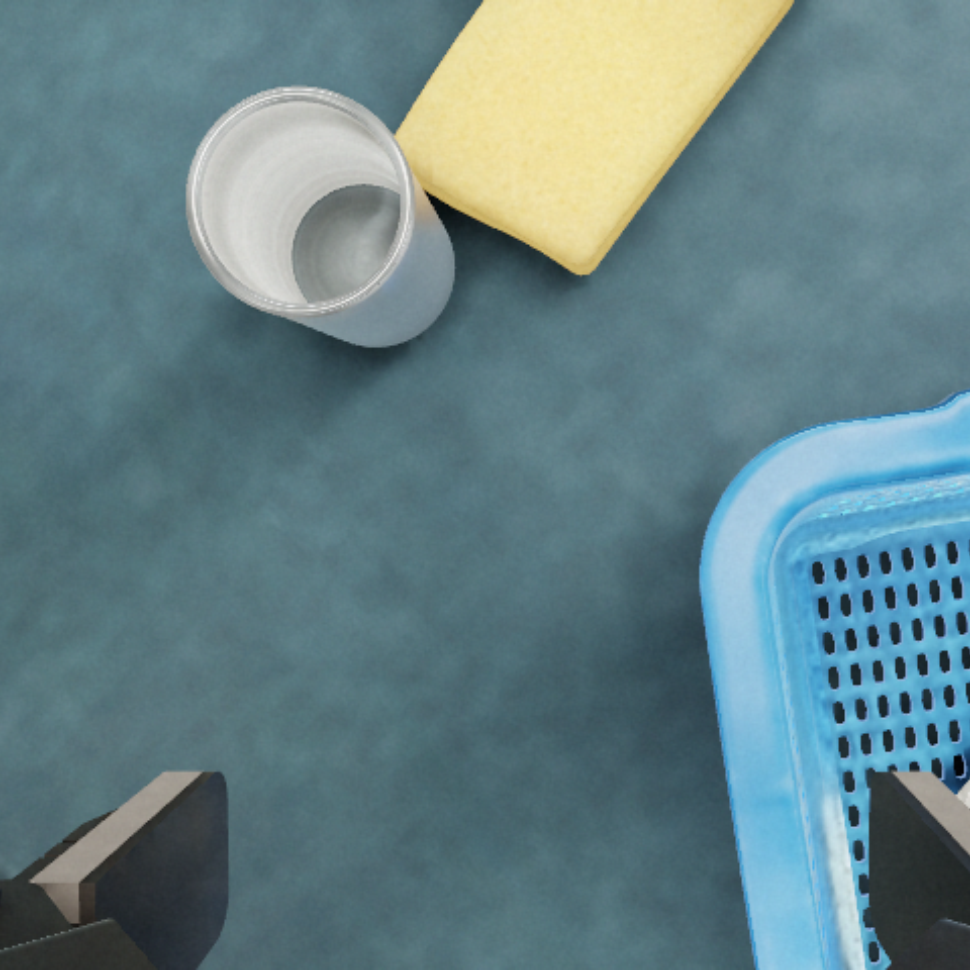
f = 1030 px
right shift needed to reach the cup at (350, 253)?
No.

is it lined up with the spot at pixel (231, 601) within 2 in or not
No.

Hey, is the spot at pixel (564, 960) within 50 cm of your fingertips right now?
Yes.

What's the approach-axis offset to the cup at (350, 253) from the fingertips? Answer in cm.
It's 18.7 cm.

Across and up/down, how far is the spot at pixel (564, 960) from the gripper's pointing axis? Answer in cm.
In the gripper's frame, pointing the fingers straight at the spot at pixel (564, 960) calls for a shift of 0.1 cm to the left and 12.6 cm down.

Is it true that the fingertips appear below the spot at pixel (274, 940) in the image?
No.

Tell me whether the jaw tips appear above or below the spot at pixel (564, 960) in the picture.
In the picture, the jaw tips are above the spot at pixel (564, 960).

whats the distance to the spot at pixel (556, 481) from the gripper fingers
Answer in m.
The fingertips are 0.209 m from the spot at pixel (556, 481).

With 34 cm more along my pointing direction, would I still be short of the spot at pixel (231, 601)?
No.

